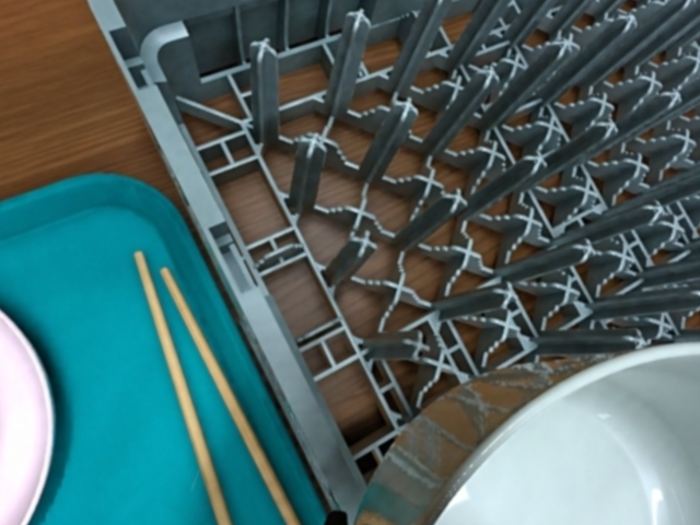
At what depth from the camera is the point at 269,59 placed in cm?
20.1

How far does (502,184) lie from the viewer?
0.241 m

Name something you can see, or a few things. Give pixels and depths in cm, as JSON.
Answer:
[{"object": "grey dishwasher rack", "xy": [220, 27], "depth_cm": 25.8}, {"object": "wooden chopstick", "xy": [256, 445], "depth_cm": 23.3}]

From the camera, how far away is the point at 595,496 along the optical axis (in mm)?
107

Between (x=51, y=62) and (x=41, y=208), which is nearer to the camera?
(x=41, y=208)

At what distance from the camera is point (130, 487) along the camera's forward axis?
0.732ft

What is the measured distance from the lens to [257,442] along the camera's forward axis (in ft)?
0.769

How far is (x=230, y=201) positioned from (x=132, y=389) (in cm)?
13.3

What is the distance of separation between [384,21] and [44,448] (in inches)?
13.83

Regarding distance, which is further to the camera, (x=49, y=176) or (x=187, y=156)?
(x=49, y=176)

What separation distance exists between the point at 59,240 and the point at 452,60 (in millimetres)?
297

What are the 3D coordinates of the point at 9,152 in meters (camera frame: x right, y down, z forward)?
(-0.215, -0.069, 0.255)

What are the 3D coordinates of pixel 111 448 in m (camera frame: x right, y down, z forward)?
(-0.138, 0.108, 0.225)

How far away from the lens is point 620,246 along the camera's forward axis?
28.7 cm

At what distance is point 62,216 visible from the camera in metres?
0.246

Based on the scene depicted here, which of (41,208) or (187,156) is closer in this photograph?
(187,156)

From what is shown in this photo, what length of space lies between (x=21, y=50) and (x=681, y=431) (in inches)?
15.40

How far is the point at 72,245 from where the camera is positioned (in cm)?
24.5
